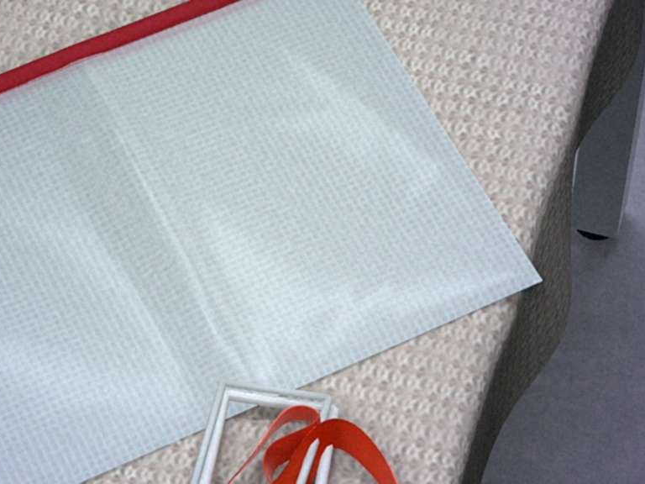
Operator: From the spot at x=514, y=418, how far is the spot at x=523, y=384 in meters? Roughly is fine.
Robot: about 0.8 m
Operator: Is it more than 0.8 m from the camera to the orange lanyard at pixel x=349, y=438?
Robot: yep
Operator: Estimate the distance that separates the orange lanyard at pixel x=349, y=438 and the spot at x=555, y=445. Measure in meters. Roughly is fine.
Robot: about 0.9 m
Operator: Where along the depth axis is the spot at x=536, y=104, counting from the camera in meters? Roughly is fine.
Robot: about 1.3 m
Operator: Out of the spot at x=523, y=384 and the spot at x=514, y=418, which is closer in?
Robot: the spot at x=523, y=384
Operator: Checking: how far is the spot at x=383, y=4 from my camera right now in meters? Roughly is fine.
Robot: about 1.4 m
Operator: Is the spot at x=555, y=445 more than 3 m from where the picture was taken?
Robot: nope
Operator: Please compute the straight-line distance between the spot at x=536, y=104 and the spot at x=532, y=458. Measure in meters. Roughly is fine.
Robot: about 0.8 m
